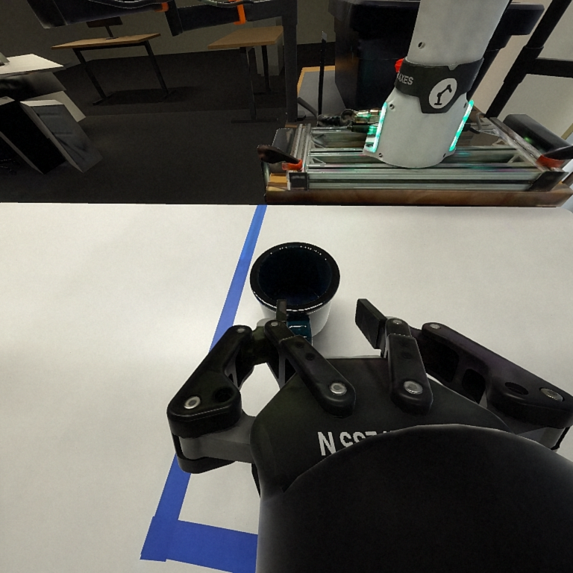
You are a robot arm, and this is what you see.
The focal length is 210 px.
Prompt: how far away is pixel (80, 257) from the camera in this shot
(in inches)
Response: 16.4 in

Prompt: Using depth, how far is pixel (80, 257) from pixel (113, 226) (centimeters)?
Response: 9.4 cm

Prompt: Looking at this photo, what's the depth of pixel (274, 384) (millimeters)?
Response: 261 mm

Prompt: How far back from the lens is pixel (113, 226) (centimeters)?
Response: 46.9 cm

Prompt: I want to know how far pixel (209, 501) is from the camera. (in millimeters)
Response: 205 mm

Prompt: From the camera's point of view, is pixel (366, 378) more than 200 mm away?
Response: No

